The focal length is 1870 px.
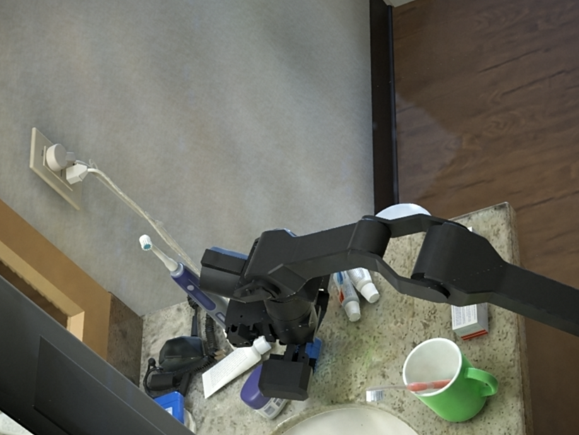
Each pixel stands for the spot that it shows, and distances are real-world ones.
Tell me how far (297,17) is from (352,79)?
0.727 feet

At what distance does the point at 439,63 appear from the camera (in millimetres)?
3778

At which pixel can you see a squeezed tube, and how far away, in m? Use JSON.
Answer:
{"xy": [346, 286], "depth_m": 2.406}

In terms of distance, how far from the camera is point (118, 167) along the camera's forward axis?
2.691 m

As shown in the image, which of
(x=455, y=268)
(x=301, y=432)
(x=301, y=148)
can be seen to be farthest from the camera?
(x=301, y=148)

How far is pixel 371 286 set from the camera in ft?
7.834

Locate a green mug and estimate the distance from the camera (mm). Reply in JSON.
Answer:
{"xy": [450, 401], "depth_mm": 2182}

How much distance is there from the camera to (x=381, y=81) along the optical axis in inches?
148.31

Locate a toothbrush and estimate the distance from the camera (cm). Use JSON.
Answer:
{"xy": [375, 391], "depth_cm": 212.1}

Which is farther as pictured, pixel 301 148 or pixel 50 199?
pixel 301 148

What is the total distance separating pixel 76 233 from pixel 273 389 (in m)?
0.419

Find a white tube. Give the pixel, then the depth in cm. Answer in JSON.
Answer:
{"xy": [224, 370], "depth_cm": 244.1}

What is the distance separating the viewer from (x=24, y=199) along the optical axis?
244.1cm

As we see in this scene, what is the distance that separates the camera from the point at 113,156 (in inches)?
105.79

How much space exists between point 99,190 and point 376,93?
1200 millimetres

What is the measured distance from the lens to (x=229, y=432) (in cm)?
240.5

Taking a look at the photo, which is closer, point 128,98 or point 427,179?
point 128,98

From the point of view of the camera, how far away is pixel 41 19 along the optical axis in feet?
8.588

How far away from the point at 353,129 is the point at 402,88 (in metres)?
0.278

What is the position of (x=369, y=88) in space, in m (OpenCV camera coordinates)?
(0.159, -0.255, 3.700)

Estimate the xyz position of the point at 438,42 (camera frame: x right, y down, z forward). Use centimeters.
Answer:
(30.3, -35.7, 381.2)
